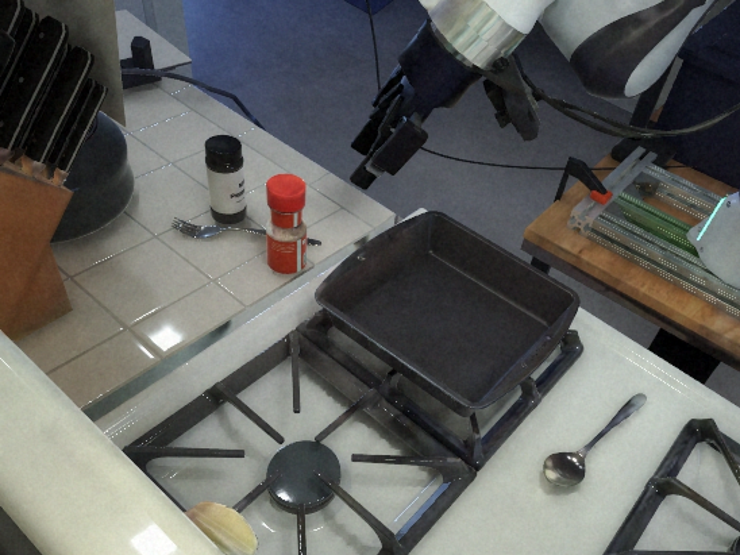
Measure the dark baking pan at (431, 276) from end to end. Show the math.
True span ≈ 24.0 cm
Edge pixels: (363, 244), (538, 368)
Span in the image = √((538 − 363)² + (368 − 244)²) = 214 px
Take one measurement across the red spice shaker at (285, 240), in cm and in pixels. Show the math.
True span ≈ 4.6 cm
Edge pixels: (266, 240), (306, 240)
Span in the image = 306 − 266 = 40 px
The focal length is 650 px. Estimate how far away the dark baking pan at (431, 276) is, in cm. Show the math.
Depth = focal length × true span / span in the image = 650 × 24.0 / 214 = 72.9 cm
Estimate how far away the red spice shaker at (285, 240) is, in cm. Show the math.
Depth = focal length × true span / span in the image = 650 × 4.6 / 40 = 74.7 cm
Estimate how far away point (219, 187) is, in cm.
79.3
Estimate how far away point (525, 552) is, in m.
0.601
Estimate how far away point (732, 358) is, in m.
0.948
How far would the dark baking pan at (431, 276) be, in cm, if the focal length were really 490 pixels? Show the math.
Depth = focal length × true span / span in the image = 490 × 24.0 / 214 = 55.0 cm
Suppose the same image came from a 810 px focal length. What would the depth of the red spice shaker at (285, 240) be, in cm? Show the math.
Depth = focal length × true span / span in the image = 810 × 4.6 / 40 = 93.1 cm
